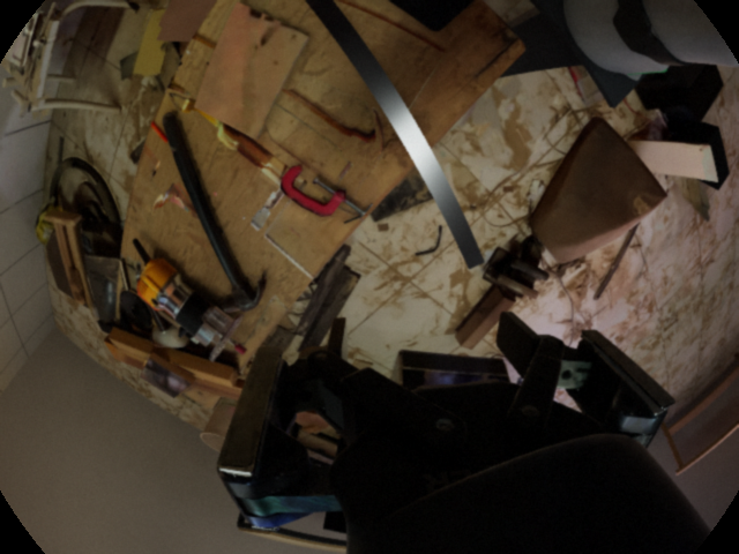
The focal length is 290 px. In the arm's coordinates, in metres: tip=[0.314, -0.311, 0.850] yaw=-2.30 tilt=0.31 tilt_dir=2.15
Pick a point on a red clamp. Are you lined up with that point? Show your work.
Red clamp: pixel (288, 179)
Spot straight below the gripper: (396, 143)
Error right in the image ≈ -0.148 m
Error up in the image ≈ 0.029 m, ignoring height (the point only appears below the landing spot because of the viewpoint)
Image right, in the arm's axes = (cos(yaw), sin(yaw)) = (cos(-2.30), sin(-2.30)) = (-0.666, -0.746)
Image up, in the arm's axes = (-sin(yaw), cos(yaw)) = (0.746, -0.666)
Move = error right × image right + error up × image up = -0.148 × (-0.666, -0.746) + 0.029 × (0.746, -0.666) = (0.120, 0.091) m
New position = tip + move = (0.314, -0.311) + (0.120, 0.091) = (0.434, -0.220) m
Length of the move = √(0.120² + 0.091²) = 0.151 m
Lined up (within 0.02 m)? 0.151 ≥ 0.02, so no
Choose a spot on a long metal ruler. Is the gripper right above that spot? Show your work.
Long metal ruler: pixel (358, 45)
Spot straight below the gripper: (396, 143)
Error right in the image ≈ -0.056 m
Error up in the image ≈ 0.193 m
Image right, in the arm's axes = (cos(yaw), sin(yaw)) = (cos(-2.30), sin(-2.30)) = (-0.666, -0.746)
Image up, in the arm's axes = (-sin(yaw), cos(yaw)) = (0.746, -0.666)
Move = error right × image right + error up × image up = -0.056 × (-0.666, -0.746) + 0.193 × (0.746, -0.666) = (0.181, -0.087) m
New position = tip + move = (0.314, -0.311) + (0.181, -0.087) = (0.495, -0.398) m
Length of the move = √(0.181² + (-0.087)²) = 0.201 m
Lined up (within 0.02 m)? 0.201 ≥ 0.02, so no
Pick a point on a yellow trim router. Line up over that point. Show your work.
Yellow trim router: pixel (155, 287)
Spot straight below the gripper: (396, 143)
Error right in the image ≈ -0.392 m
Error up in the image ≈ -0.109 m
Image right, in the arm's axes = (cos(yaw), sin(yaw)) = (cos(-2.30), sin(-2.30)) = (-0.666, -0.746)
Image up, in the arm's axes = (-sin(yaw), cos(yaw)) = (0.746, -0.666)
Move = error right × image right + error up × image up = -0.392 × (-0.666, -0.746) + (-0.109) × (0.746, -0.666) = (0.180, 0.365) m
New position = tip + move = (0.314, -0.311) + (0.180, 0.365) = (0.494, 0.054) m
Length of the move = √(0.180² + 0.365²) = 0.407 m
Lined up before moving (within 0.02 m)? 0.407 ≥ 0.02, so no
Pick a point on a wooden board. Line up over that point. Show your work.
Wooden board: pixel (241, 51)
Spot straight below the gripper: (396, 143)
Error right in the image ≈ -0.195 m
Error up in the image ≈ 0.204 m
Image right, in the arm's axes = (cos(yaw), sin(yaw)) = (cos(-2.30), sin(-2.30)) = (-0.666, -0.746)
Image up, in the arm's axes = (-sin(yaw), cos(yaw)) = (0.746, -0.666)
Move = error right × image right + error up × image up = -0.195 × (-0.666, -0.746) + 0.204 × (0.746, -0.666) = (0.282, 0.010) m
New position = tip + move = (0.314, -0.311) + (0.282, 0.010) = (0.596, -0.301) m
Length of the move = √(0.282² + 0.010²) = 0.282 m
Lined up before moving (within 0.02 m)? 0.282 ≥ 0.02, so no
